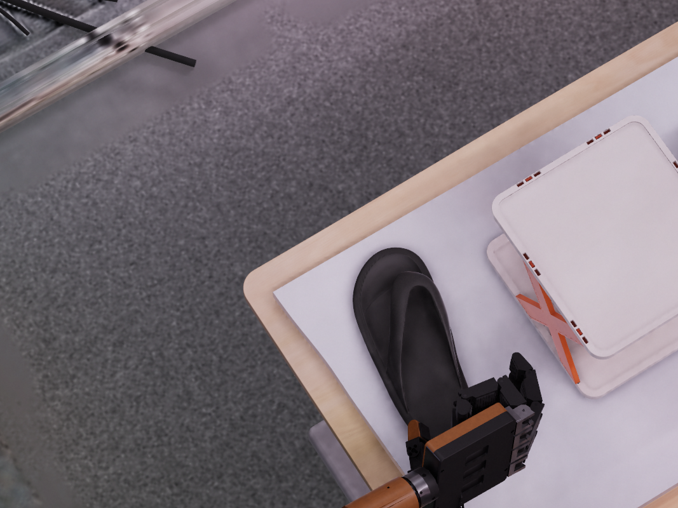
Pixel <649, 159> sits 4.29 m from the camera.
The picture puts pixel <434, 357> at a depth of 4.35 m.
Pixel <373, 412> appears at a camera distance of 4.35 m.
